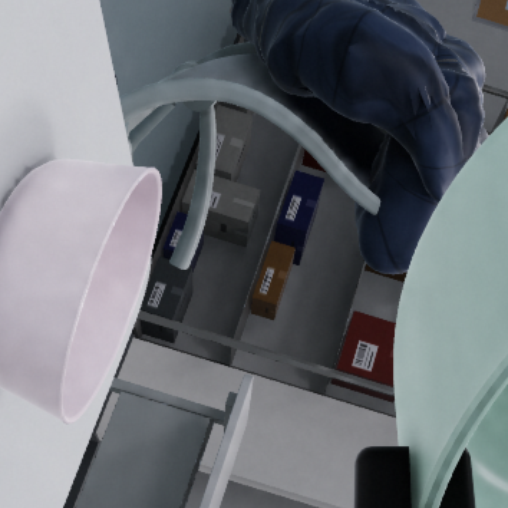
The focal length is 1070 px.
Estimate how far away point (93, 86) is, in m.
0.515
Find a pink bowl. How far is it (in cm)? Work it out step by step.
Location: (38, 286)
Endpoints: (19, 397), (97, 162)
Size in pixels = sqrt((97 - 19)^2 + (397 - 162)^2) = 248 px
Real size ≈ 10.1 cm
Depth = focal length * real size / size in pixels = 1070 * 10.1 / 248 = 43.6 cm
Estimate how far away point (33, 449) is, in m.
0.621
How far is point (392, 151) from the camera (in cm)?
125.6
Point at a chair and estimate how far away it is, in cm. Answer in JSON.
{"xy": [320, 83], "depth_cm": 120.5}
